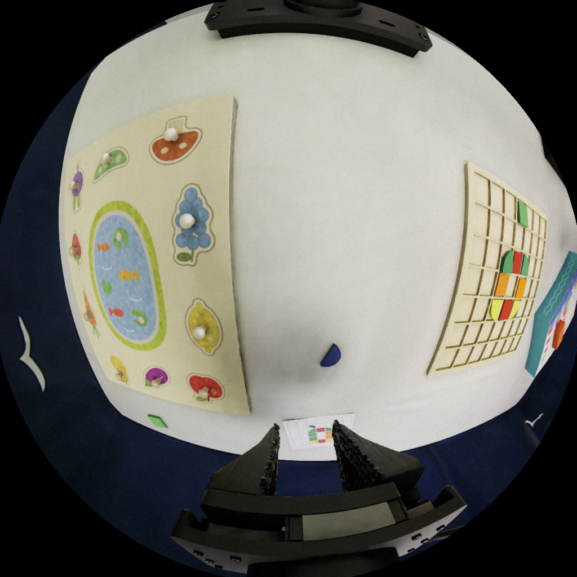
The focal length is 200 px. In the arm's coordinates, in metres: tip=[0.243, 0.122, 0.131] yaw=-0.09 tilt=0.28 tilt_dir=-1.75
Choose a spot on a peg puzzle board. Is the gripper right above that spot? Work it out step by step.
Peg puzzle board: at (120, 260)
Spot straight below the gripper: (304, 377)
Error right in the image ~ -0.165 m
Error up in the image ~ 0.114 m
Image right, in the arm's axes = (cos(yaw), sin(yaw)) = (cos(-0.09), sin(-0.09)) = (0.996, -0.090)
Image up, in the arm's axes = (-sin(yaw), cos(yaw)) = (0.090, 0.996)
Move = error right * image right + error up * image up = -0.165 * (0.996, -0.090) + 0.114 * (0.090, 0.996) = (-0.154, 0.128) m
Goal = tip + move = (0.243, 0.122) + (-0.154, 0.128) = (0.089, 0.250) m
Length of the move = sqrt((-0.154)**2 + 0.128**2) = 0.200 m
Lined up (within 0.02 m)? 0.200 >= 0.02, so no
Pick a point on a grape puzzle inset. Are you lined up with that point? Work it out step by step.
Grape puzzle inset: at (193, 239)
Spot straight below the gripper: (304, 377)
Error right in the image ~ -0.083 m
Error up in the image ~ 0.126 m
Image right, in the arm's axes = (cos(yaw), sin(yaw)) = (cos(-0.09), sin(-0.09)) = (0.996, -0.090)
Image up, in the arm's axes = (-sin(yaw), cos(yaw)) = (0.090, 0.996)
Move = error right * image right + error up * image up = -0.083 * (0.996, -0.090) + 0.126 * (0.090, 0.996) = (-0.071, 0.133) m
Goal = tip + move = (0.243, 0.122) + (-0.071, 0.133) = (0.172, 0.255) m
Length of the move = sqrt((-0.071)**2 + 0.133**2) = 0.151 m
Lined up (within 0.02 m)? 0.151 >= 0.02, so no
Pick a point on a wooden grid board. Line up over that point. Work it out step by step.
Wooden grid board: at (469, 310)
Spot straight below the gripper: (304, 377)
Error right in the image ~ 0.170 m
Error up in the image ~ 0.067 m
Image right, in the arm's axes = (cos(yaw), sin(yaw)) = (cos(-0.09), sin(-0.09)) = (0.996, -0.090)
Image up, in the arm's axes = (-sin(yaw), cos(yaw)) = (0.090, 0.996)
Move = error right * image right + error up * image up = 0.170 * (0.996, -0.090) + 0.067 * (0.090, 0.996) = (0.175, 0.051) m
Goal = tip + move = (0.243, 0.122) + (0.175, 0.051) = (0.418, 0.173) m
Length of the move = sqrt(0.175**2 + 0.051**2) = 0.182 m
Already lined up (within 0.02 m)? 0.182 >= 0.02, so no
